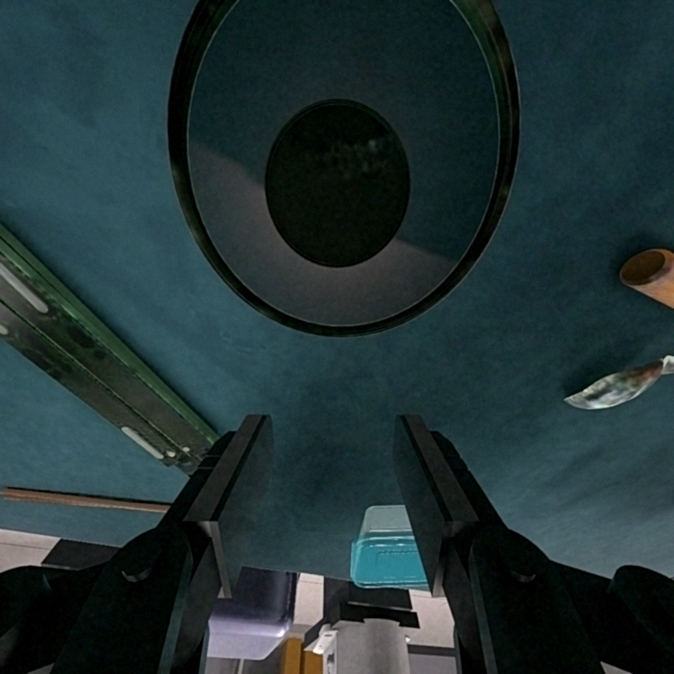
[request] Please report the distance between the lens and the silver utensil seen at (632,378).
Options: 39 in | 7 in | 22 in | 12 in
[reply] 7 in
[request] Please report the distance between the lens and the brown sticks seen at (10,492).
Options: 5 in | 23 in | 11 in
[reply] 11 in
[request] Please report the distance between the lens and pixel (388,176).
Options: 6 in | 11 in
[reply] 6 in
[request] Please report the distance between the lens and the long dark flat slab seen at (45,338).
Options: 14 in | 29 in | 7 in
[reply] 7 in
[request] Please report the distance between the lens and the dark translucent cup seen at (391,109).
Options: 2 in | 4 in
[reply] 4 in
[request] Please report the distance between the lens and pixel (81,395).
Options: 26 in | 8 in | 14 in
[reply] 8 in
